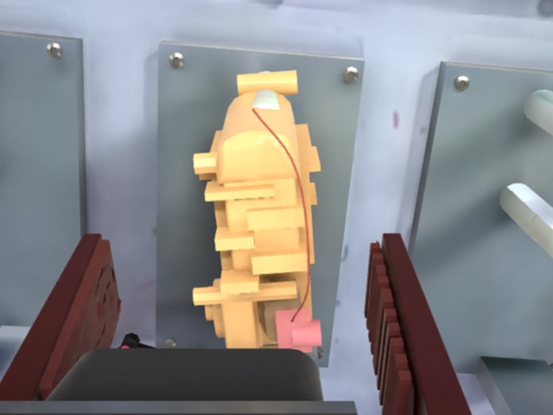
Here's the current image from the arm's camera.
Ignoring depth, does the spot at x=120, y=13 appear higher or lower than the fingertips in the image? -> In the image, the spot at x=120, y=13 appears higher than the fingertips.
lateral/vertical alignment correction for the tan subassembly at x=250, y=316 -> Right by 0 centimeters, down by 2 centimeters.
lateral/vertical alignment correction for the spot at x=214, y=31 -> Left by 1 centimeter, up by 3 centimeters.
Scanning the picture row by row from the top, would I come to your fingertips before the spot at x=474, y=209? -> No.
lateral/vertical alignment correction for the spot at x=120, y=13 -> Left by 5 centimeters, up by 3 centimeters.
